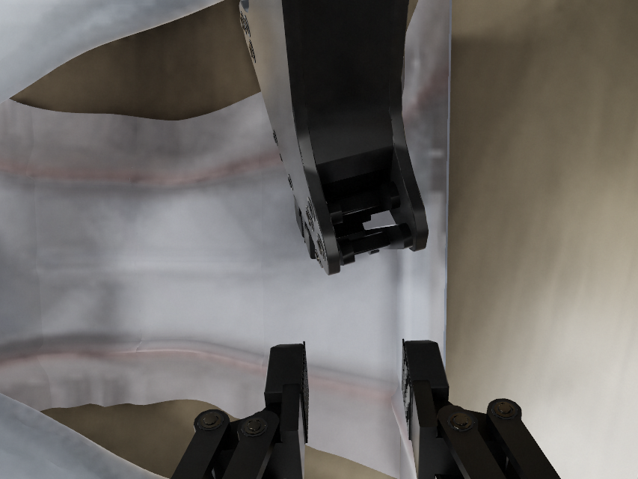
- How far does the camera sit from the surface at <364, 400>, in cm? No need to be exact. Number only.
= 25
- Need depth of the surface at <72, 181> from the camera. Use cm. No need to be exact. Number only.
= 25
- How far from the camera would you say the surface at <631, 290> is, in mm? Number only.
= 242
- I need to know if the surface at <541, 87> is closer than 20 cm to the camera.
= No
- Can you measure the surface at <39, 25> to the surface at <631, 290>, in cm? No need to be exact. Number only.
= 21
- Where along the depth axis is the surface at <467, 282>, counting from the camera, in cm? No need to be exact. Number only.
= 25
